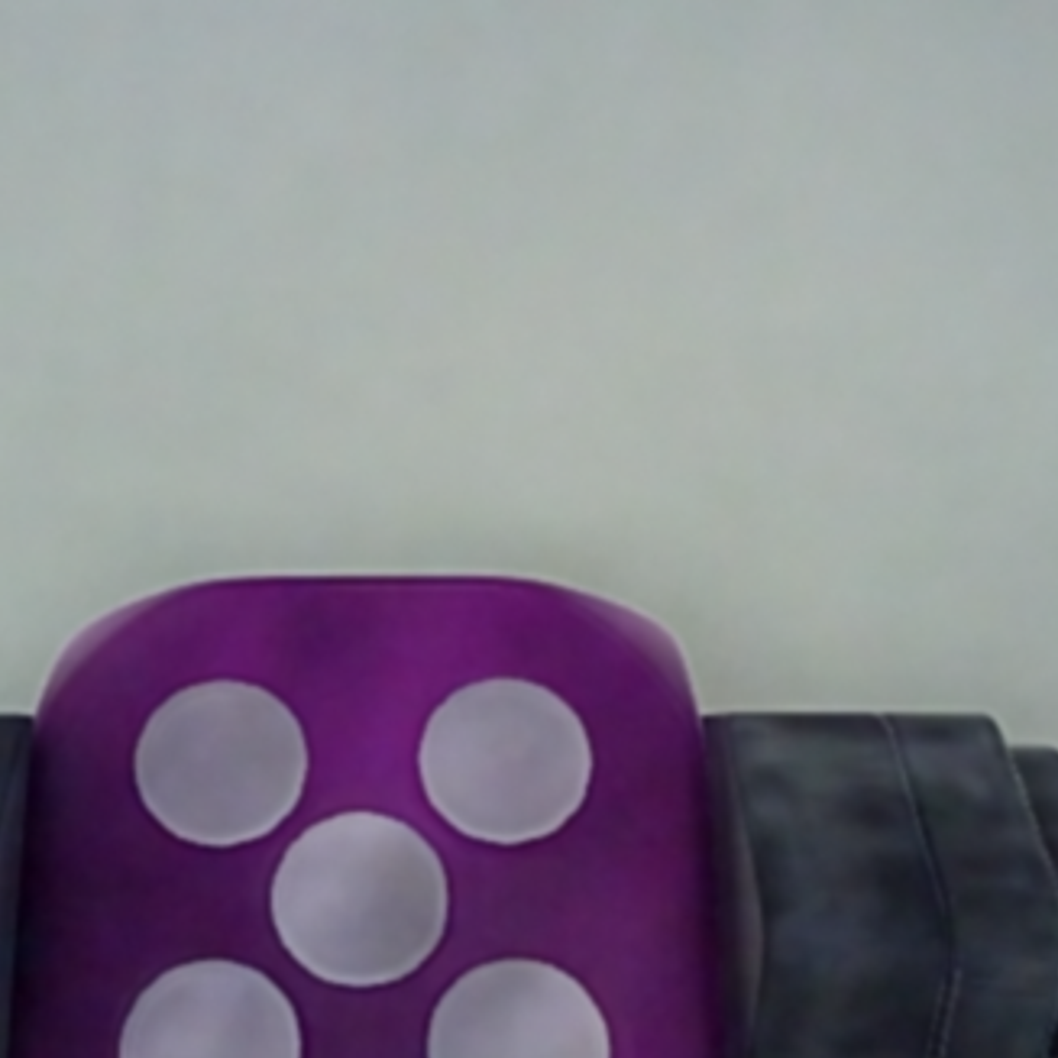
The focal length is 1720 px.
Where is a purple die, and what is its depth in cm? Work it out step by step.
Location: (354, 797)
Opposite edges: (16, 928), (717, 928)
Size in pixels = 717 - 16 = 701 px
Real size ~ 3.4 cm
Depth = focal length * real size / size in pixels = 1720 * 3.4 / 701 = 8.3 cm
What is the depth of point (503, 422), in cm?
14.7
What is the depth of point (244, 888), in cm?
8.5
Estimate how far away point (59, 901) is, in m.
0.085
